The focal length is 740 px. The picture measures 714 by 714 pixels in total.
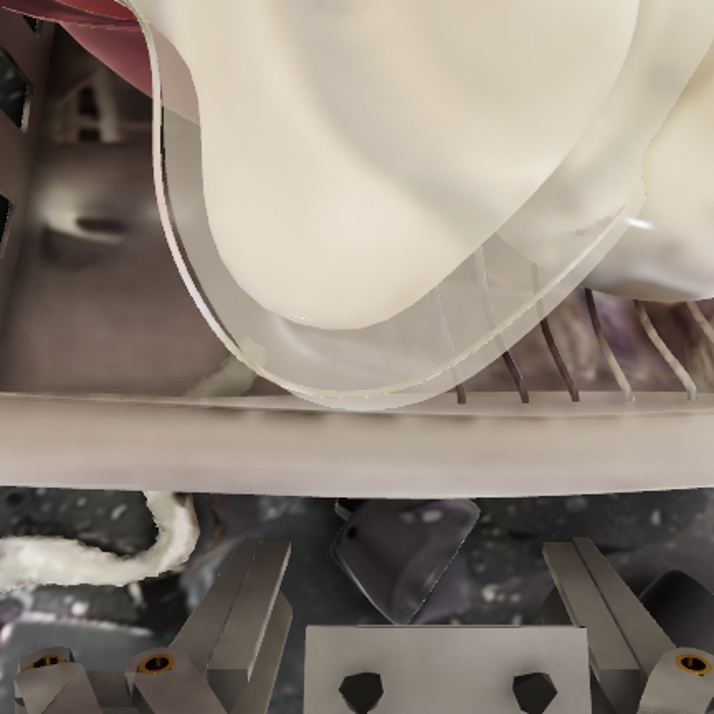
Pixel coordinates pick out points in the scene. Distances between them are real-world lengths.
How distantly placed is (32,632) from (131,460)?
0.109 m

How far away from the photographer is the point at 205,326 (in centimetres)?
25.1

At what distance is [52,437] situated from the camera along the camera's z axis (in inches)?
5.90

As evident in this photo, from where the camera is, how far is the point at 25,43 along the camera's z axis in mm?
257

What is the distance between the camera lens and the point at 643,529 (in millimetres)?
251

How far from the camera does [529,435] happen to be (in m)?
0.158

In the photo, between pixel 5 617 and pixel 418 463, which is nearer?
pixel 418 463

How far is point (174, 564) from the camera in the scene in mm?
230

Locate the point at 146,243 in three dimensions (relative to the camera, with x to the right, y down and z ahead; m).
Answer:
(-0.072, -0.039, 0.258)

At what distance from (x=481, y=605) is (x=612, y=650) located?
101mm

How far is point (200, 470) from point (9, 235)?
13.6 cm

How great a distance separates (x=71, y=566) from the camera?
0.741 feet

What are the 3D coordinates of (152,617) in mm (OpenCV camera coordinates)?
(-61, 79, 231)

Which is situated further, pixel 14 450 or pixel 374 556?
pixel 374 556

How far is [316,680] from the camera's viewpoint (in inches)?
2.81

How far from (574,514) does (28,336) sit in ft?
0.611

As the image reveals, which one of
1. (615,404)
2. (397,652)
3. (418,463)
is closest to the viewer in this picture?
(397,652)

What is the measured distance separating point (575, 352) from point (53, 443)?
17.8 cm

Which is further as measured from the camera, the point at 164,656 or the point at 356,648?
the point at 164,656

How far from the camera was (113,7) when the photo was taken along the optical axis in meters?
0.250

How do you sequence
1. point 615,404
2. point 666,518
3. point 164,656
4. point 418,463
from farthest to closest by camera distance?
1. point 666,518
2. point 615,404
3. point 418,463
4. point 164,656

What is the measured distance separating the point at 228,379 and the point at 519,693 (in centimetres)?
18.7

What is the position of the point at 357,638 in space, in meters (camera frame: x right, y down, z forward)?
(0.000, 0.027, 0.072)
